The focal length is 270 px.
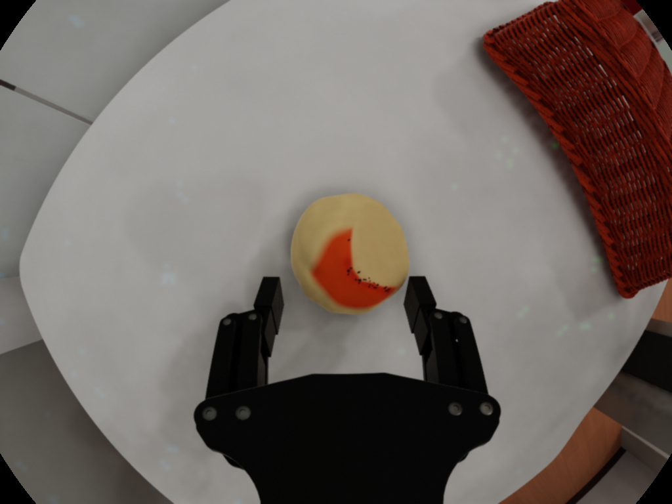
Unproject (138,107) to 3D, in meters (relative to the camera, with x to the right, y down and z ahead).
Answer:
(-0.162, -0.119, 0.158)

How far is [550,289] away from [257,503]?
0.321 meters

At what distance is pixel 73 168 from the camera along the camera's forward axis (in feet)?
0.524

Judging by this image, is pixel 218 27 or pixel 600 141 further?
pixel 218 27

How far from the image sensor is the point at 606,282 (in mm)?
161

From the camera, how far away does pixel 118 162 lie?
6.28 inches

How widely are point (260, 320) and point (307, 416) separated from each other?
44 mm

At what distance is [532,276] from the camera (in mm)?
161

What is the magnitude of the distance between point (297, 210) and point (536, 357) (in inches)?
8.48

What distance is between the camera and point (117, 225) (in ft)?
0.529

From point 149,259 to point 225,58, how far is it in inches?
6.34

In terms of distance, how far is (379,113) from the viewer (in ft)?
0.518

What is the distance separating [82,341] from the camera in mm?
166

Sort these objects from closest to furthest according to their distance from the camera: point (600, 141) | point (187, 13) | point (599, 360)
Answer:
point (600, 141) < point (187, 13) < point (599, 360)

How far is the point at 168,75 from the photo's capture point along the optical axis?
0.514 feet

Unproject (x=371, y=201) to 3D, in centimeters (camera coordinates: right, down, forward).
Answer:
(1.7, -2.4, 12.3)
